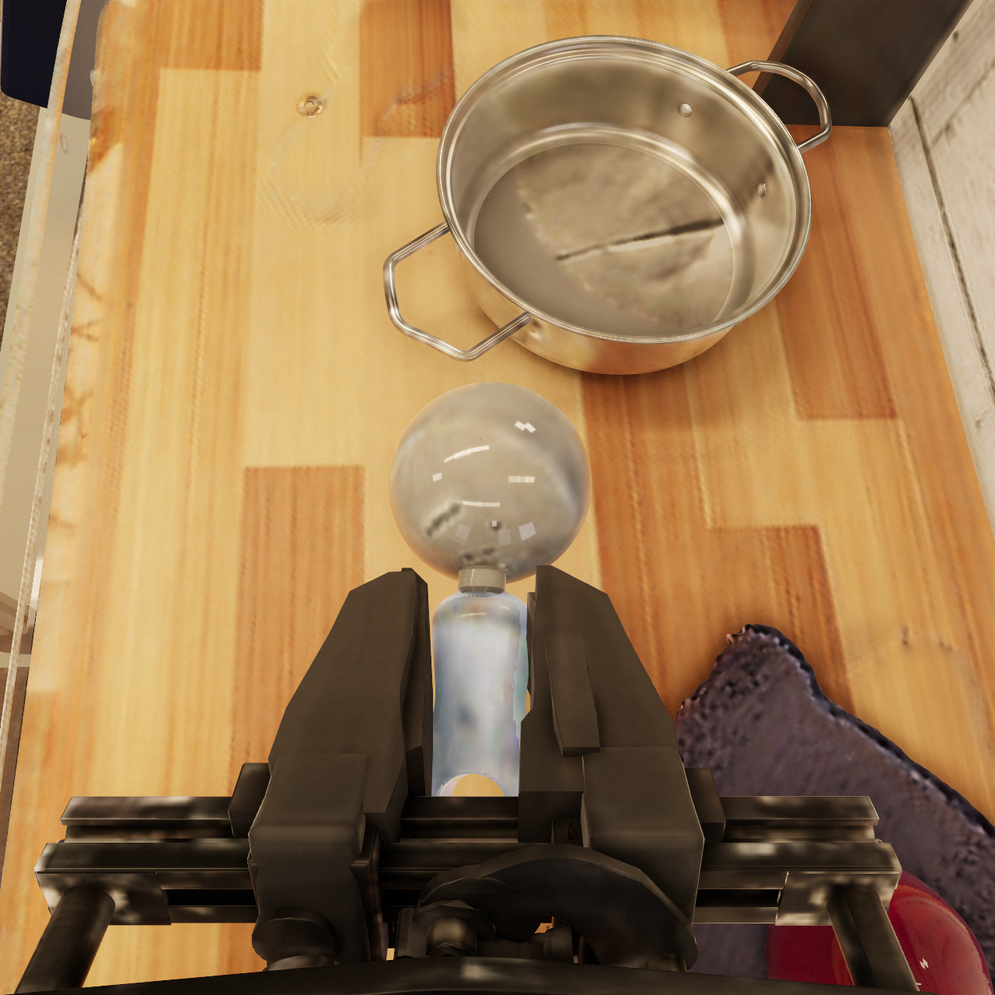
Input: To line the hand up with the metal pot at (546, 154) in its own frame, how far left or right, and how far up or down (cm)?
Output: right by 1.7 centimeters and up by 4.9 centimeters
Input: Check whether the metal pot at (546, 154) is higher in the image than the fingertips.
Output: yes
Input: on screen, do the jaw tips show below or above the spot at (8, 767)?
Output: above
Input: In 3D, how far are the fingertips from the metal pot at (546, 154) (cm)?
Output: about 17.7 centimeters
